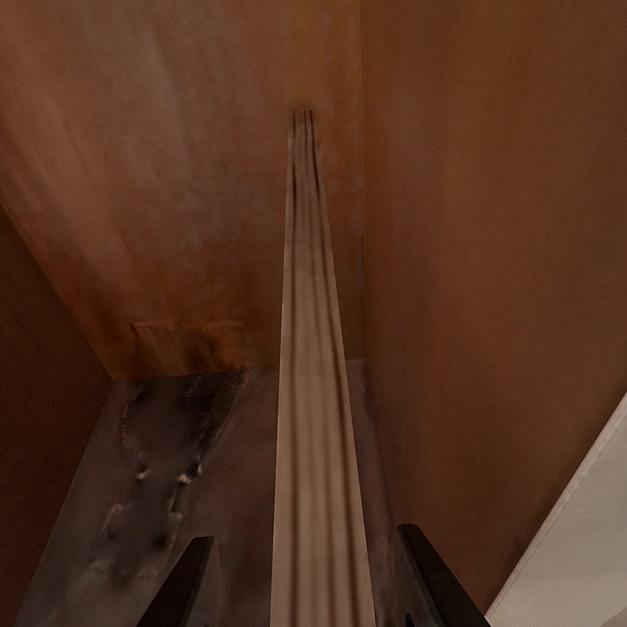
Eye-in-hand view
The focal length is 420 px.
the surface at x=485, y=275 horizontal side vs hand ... Right.
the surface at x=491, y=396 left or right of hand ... Right.
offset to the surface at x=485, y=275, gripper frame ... Right by 1.6 inches, then up by 2.1 inches, then forward by 0.9 inches.
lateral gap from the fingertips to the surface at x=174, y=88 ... Left by 3.1 inches.
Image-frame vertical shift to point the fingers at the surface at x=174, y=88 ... Up.
